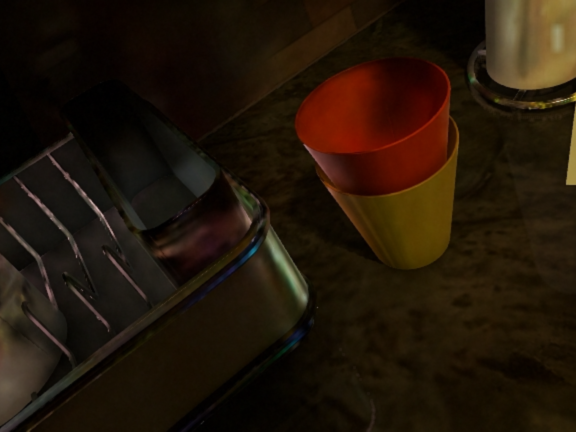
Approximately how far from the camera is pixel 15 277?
34.2 centimetres

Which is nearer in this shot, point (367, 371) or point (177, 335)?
point (177, 335)

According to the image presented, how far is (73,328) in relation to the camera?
374mm

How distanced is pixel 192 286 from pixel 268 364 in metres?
0.077

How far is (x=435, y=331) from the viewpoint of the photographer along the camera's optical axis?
0.325 meters

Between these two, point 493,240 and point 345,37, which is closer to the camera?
point 493,240

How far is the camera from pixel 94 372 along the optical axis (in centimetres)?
24.6

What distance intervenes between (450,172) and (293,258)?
147 mm

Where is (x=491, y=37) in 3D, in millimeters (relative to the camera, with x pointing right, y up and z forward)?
(160, 140, 425)

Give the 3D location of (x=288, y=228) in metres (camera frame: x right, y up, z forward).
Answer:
(0.001, -0.010, 0.434)

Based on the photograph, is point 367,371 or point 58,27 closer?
point 367,371

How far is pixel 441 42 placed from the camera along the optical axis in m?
0.535

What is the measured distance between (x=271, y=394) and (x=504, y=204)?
7.86 inches

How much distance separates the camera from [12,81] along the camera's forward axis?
460 mm

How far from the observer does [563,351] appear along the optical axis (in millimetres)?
288

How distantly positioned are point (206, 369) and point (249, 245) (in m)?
0.073

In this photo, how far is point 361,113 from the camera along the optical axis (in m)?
0.349

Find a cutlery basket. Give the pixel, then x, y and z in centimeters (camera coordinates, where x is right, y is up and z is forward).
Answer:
(116, 115), at (-12.8, 7.5, 41.9)

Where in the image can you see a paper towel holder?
[477, 86]
